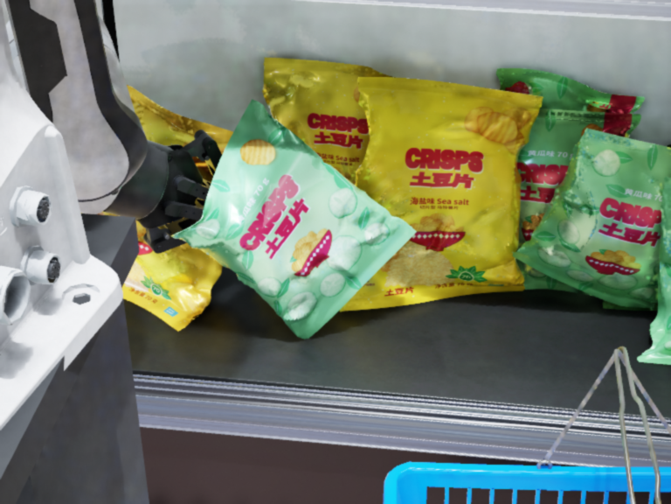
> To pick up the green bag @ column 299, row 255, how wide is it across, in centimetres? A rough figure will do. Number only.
18
